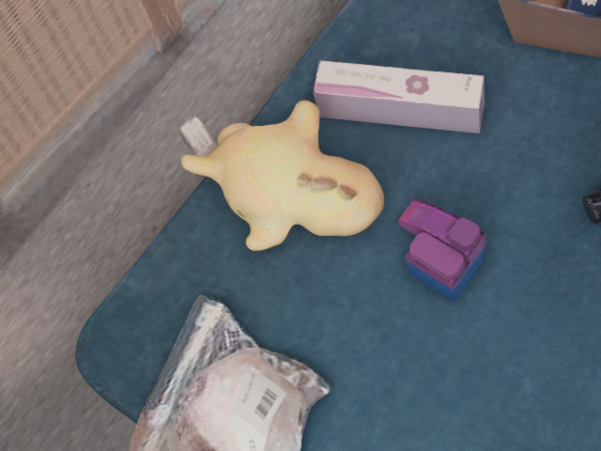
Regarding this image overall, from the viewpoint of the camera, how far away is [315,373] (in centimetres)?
154.6

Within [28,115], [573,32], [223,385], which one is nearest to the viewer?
[223,385]

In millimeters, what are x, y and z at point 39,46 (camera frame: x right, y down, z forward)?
(-439, -301, 2314)

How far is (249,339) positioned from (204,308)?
6.6 centimetres

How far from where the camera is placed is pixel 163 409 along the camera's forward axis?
1.550m

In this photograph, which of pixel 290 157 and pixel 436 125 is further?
pixel 436 125

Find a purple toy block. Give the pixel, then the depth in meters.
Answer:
(448, 278), 1.517 meters

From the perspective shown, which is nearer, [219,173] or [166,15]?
[219,173]

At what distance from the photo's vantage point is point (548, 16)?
5.220ft

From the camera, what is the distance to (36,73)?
2.353m

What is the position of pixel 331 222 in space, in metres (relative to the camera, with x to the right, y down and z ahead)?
(0.036, -0.004, 1.558)

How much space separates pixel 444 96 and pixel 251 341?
1.189 feet

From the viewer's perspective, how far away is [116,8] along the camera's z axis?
2427mm

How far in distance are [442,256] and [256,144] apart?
9.62 inches

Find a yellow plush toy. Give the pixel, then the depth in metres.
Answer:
(253,178), 1.546 metres

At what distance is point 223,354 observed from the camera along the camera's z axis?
1.568 m

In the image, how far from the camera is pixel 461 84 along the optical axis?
63.12 inches

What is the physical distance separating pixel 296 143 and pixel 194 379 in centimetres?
29.2

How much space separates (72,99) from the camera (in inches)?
98.01
